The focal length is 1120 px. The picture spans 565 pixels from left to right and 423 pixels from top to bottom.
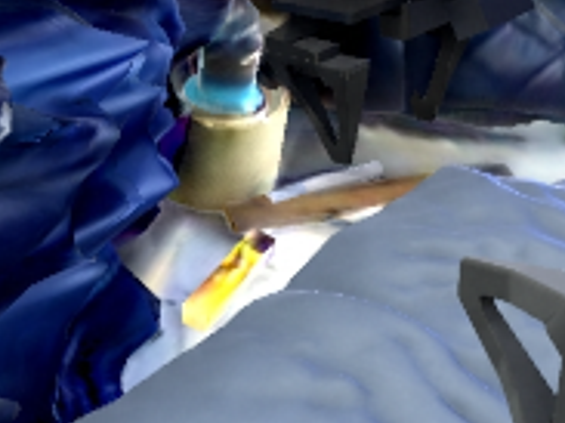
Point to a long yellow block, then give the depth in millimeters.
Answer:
(205, 297), 663 millimeters

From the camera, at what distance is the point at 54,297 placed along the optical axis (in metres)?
0.537

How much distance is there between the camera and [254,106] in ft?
2.359

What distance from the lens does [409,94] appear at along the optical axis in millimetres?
730

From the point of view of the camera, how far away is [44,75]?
46.9 cm

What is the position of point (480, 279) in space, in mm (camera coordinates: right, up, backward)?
(59, -20, -335)

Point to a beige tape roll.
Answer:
[254,162]

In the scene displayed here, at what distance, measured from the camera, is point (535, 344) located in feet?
1.661

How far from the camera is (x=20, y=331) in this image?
54.0 centimetres

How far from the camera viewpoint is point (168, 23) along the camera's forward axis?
1.964 feet

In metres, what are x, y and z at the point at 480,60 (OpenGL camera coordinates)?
(0.129, 0.099, -0.720)

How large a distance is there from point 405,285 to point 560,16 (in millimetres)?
300

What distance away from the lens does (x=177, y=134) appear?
703mm
